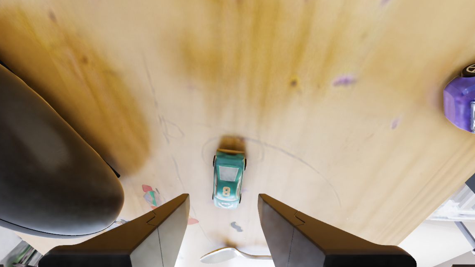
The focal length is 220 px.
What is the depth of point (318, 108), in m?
0.14
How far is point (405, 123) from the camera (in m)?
0.14
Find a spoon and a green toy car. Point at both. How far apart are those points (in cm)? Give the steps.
Spoon: at (210, 257), depth ≈ 27.9 cm
Green toy car: at (228, 174), depth ≈ 16.3 cm
Gap across the image ≈ 11.7 cm
Depth gap = 27.9 − 16.3 = 11.6 cm
Distance = √(gap across the image² + depth gap²) = √(11.7² + 11.6²) = 16.5 cm
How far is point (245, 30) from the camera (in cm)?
11.5
